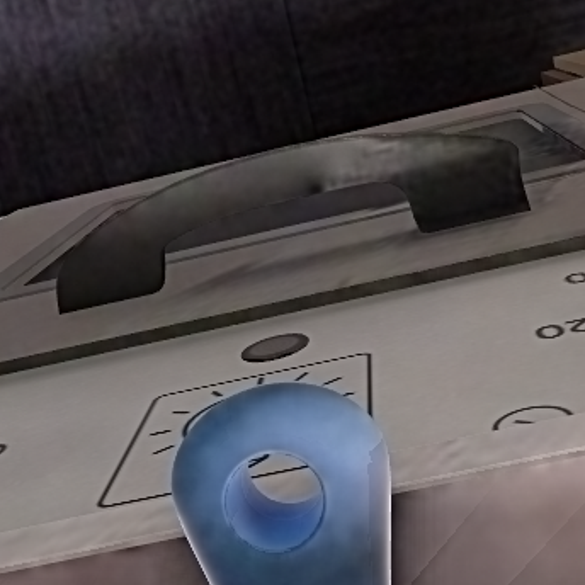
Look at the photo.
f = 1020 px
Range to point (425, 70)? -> 72.5 centimeters
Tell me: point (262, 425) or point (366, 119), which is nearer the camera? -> Point (262, 425)
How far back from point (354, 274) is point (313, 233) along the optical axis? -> 5.7 centimeters
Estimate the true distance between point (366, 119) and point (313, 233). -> 46.4 centimeters
